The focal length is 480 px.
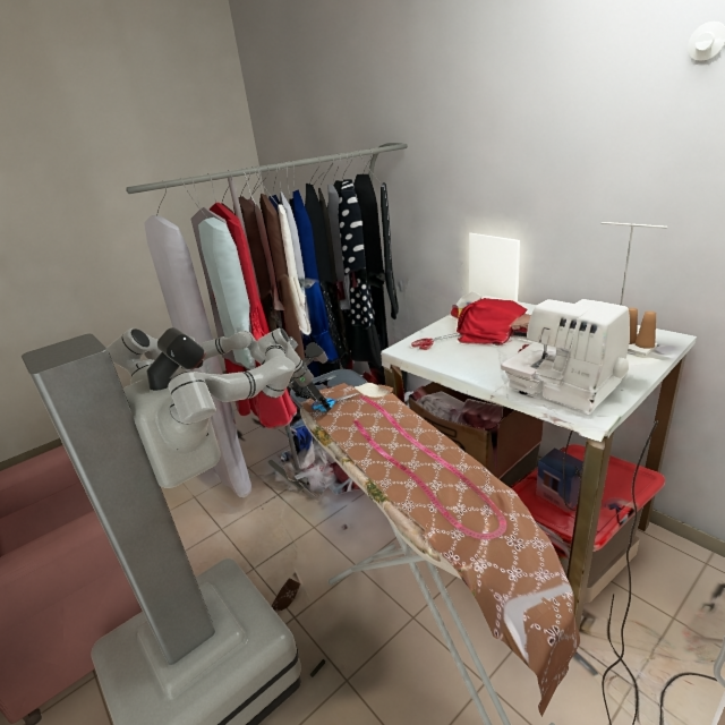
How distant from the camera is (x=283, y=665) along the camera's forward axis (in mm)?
1583

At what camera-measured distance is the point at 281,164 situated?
205.5 cm

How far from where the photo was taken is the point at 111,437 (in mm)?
1167

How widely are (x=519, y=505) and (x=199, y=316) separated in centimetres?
151.5

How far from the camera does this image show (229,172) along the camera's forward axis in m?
1.92

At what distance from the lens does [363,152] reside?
2.31m

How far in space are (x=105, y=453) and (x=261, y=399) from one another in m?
1.00

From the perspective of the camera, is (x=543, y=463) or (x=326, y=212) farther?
(x=326, y=212)

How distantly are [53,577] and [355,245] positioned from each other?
176.7cm

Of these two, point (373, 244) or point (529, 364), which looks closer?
point (529, 364)

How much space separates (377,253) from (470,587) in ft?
5.88

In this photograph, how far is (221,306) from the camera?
1.89 m

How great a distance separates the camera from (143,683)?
148.7cm

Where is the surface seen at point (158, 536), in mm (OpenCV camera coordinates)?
(-571, 485, 1327)

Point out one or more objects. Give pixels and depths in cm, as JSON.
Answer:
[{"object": "white garment", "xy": [284, 228], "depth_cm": 192.4}, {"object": "white overlock sewing machine", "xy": [577, 377], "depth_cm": 137.9}, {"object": "brown patterned fabric", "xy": [504, 582], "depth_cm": 104.4}, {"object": "black garment", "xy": [360, 340], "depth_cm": 251.6}]

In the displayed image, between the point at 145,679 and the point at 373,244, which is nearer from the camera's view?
the point at 145,679

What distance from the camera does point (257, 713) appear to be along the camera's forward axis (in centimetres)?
156.8

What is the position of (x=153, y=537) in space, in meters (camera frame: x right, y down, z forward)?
(-0.580, 0.485, 1.319)
